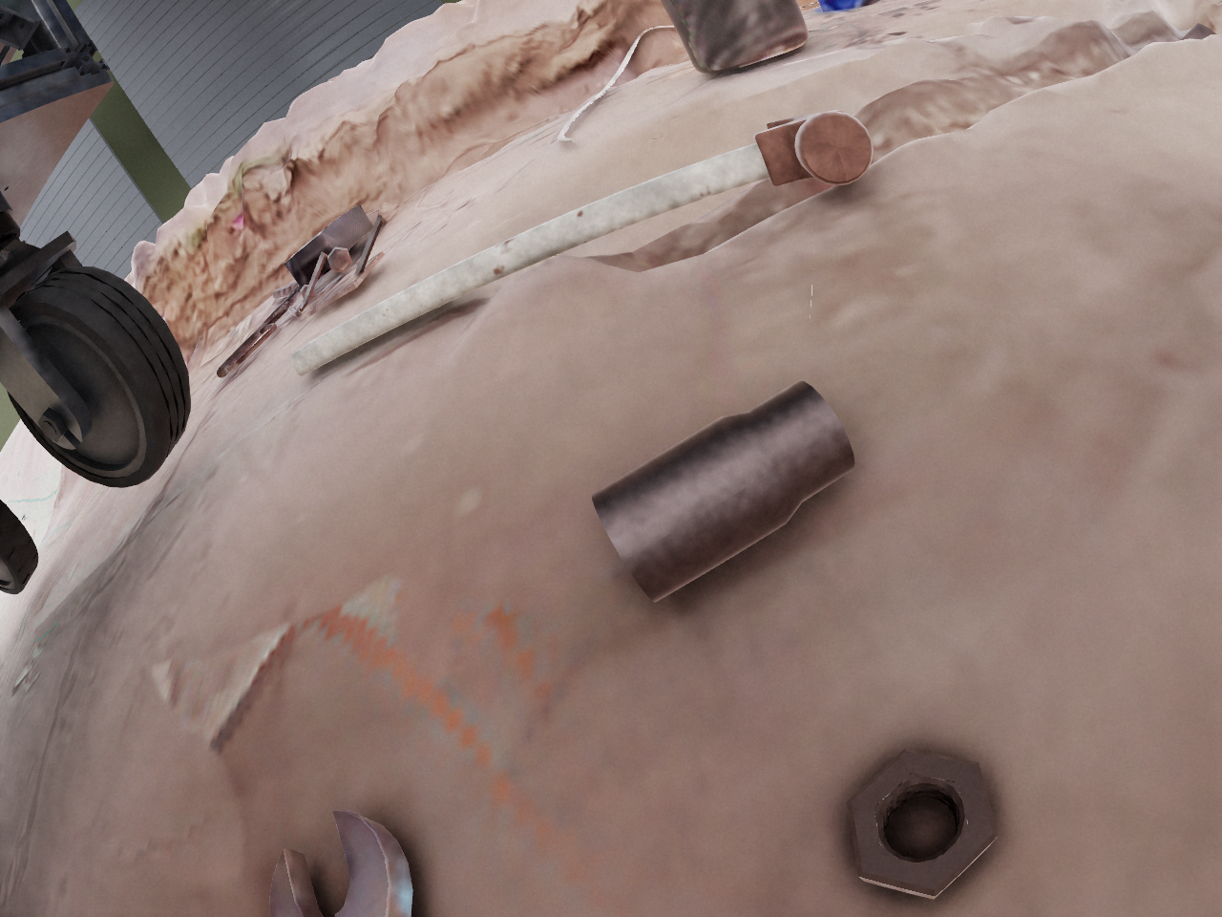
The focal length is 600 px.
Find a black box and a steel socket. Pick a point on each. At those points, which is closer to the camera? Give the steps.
Black box: at (340, 246), depth ≈ 55.6 cm
Steel socket: at (684, 536), depth ≈ 8.4 cm
Depths: 8.4 < 55.6
Answer: steel socket
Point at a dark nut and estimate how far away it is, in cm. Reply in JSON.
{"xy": [885, 788], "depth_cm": 5.2}
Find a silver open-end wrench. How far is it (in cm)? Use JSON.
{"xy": [370, 847], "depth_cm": 7.8}
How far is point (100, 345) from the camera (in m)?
0.234
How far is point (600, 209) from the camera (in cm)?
23.7
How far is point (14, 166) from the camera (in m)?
0.201
